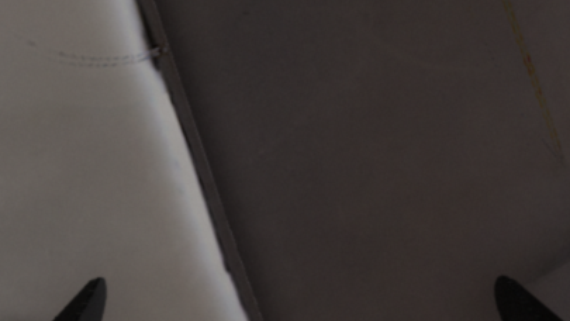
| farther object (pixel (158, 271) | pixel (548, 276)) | Pixel (548, 276). |
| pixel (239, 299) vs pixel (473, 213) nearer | Pixel (239, 299). |
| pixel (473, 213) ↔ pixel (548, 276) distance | 1.8 in. |
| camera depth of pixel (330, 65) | 7.8 in. |
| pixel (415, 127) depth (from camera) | 8.3 in. |
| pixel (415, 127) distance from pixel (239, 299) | 3.6 in. |
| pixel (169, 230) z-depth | 7.1 in. |
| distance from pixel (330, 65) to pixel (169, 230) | 3.2 in. |
